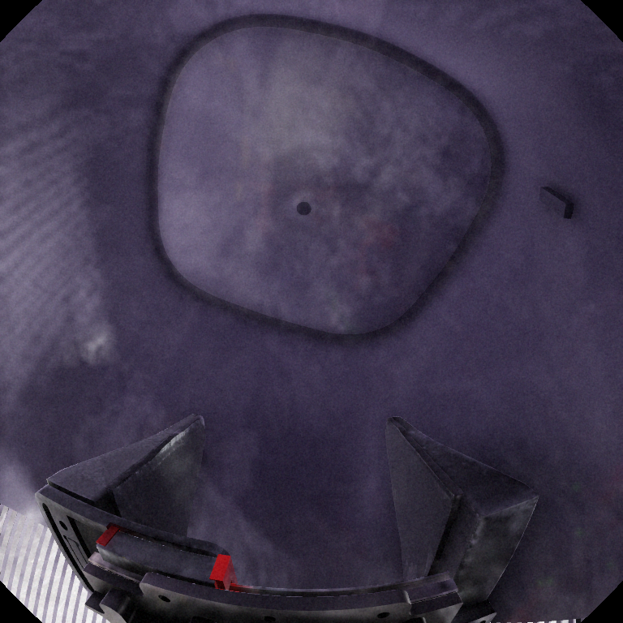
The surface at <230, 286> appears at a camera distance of 20.3cm.
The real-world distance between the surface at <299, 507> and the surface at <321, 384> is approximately 8.7cm.
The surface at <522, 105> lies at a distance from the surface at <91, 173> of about 18.6cm.
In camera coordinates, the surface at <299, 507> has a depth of 13.9cm.
